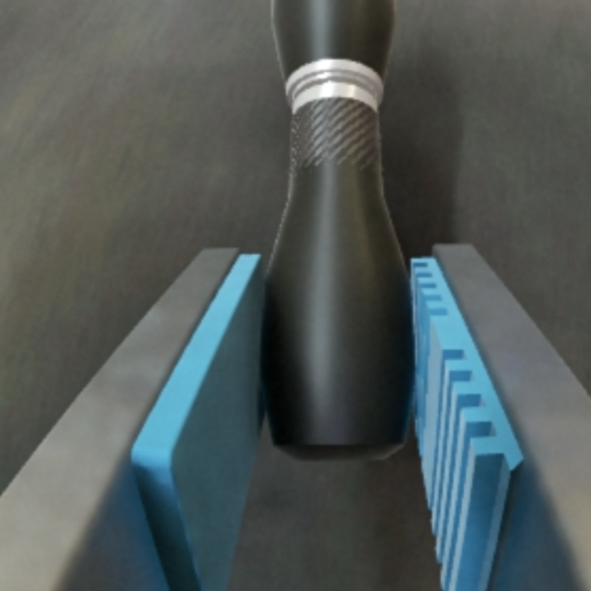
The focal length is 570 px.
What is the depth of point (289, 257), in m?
0.074
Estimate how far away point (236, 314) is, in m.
0.061
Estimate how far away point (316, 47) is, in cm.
8.3
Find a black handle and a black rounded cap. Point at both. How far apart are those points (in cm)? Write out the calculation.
Black handle: pixel (337, 221), depth ~ 7.4 cm
Black rounded cap: pixel (335, 43), depth ~ 8.3 cm
Difference across the image ~ 3.0 cm
Depth difference = 8.3 - 7.4 = 0.9 cm
Straight-line distance = sqrt(difference across the image**2 + depth difference**2) = sqrt(3.0**2 + 0.9**2) = 3.1 cm
